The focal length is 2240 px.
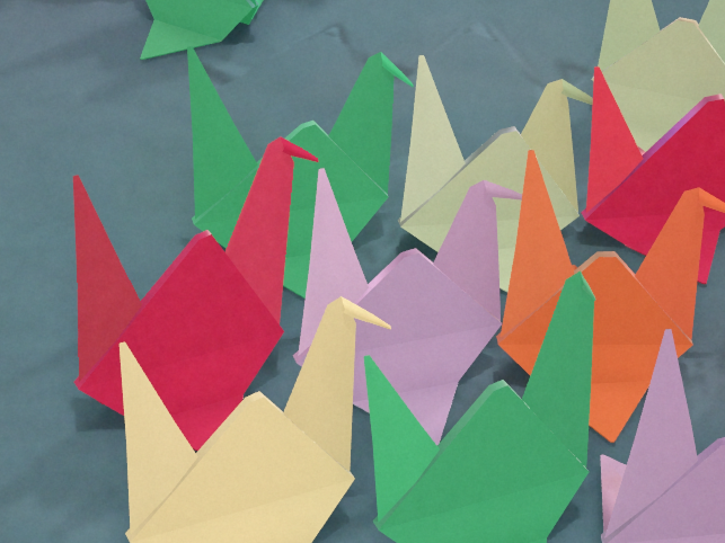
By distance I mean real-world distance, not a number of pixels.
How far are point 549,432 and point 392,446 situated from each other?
2.9 cm

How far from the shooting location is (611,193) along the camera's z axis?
0.46m

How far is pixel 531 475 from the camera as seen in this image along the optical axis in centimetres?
37.9

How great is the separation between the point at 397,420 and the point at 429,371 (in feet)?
0.19

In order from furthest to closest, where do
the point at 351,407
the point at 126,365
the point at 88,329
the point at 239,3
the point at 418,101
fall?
the point at 239,3 > the point at 418,101 > the point at 88,329 > the point at 351,407 > the point at 126,365

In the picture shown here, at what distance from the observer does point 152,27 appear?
54.9 cm

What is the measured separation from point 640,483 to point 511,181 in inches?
4.18

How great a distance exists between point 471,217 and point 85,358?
75 millimetres

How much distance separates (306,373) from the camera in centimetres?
36.8

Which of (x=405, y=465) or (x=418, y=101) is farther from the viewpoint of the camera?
(x=418, y=101)

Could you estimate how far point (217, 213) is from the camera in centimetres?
45.3

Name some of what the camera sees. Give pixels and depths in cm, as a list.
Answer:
- red crane [622, 197]: 45.8 cm
- cream crane [255, 495]: 37.6 cm
- green crane [219, 6]: 54.0 cm

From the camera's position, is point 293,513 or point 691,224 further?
point 691,224

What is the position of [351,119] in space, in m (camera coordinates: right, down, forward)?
(-0.002, -0.031, 0.450)

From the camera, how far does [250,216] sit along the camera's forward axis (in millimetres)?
405

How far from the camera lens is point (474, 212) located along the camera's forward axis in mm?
407

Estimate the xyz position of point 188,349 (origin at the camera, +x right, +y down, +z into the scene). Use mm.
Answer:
(-32, 14, 412)

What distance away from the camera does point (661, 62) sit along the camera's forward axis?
498 mm
